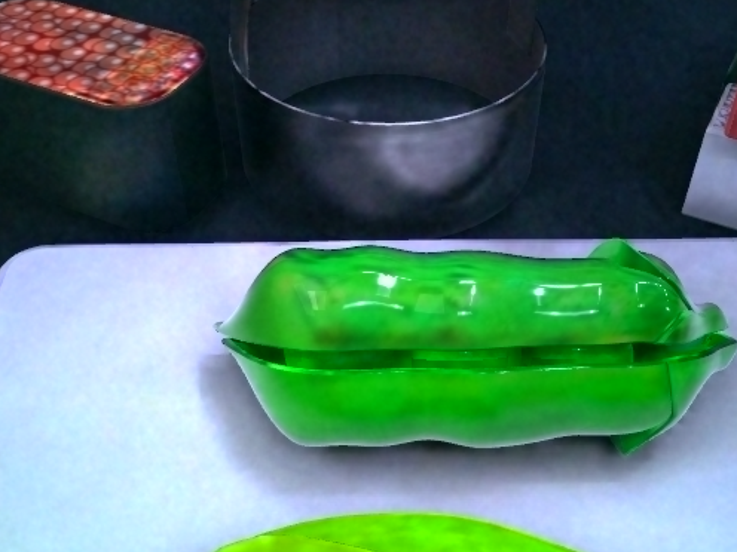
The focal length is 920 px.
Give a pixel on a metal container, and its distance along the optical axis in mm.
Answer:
(330,186), 203 mm

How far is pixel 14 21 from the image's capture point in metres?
0.22

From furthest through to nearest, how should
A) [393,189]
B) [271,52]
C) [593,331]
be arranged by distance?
1. [271,52]
2. [393,189]
3. [593,331]

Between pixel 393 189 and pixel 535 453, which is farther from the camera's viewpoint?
pixel 393 189

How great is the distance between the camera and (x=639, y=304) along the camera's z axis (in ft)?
0.48

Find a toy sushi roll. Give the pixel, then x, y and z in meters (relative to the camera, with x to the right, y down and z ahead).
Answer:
(51, 129), at (-0.070, -0.032, 0.204)

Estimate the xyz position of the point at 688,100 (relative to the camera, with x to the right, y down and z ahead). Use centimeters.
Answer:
(8.9, -4.9, 25.5)

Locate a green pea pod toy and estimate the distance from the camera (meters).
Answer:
(342,405), 0.142 meters

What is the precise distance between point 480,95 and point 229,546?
17.2cm

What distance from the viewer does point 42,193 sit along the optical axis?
0.22 m

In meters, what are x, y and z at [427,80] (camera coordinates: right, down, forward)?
(0.017, -0.056, 0.263)

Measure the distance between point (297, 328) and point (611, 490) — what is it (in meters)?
0.06

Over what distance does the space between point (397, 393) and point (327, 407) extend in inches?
0.44

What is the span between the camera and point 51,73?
20.1cm

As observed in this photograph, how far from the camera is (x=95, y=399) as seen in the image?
0.17 m

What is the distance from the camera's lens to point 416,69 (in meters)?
0.26

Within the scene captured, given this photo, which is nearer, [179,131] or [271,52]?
[179,131]

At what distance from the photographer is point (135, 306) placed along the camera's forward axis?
0.19 m

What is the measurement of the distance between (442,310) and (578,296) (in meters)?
0.02

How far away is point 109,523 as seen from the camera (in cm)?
15.0
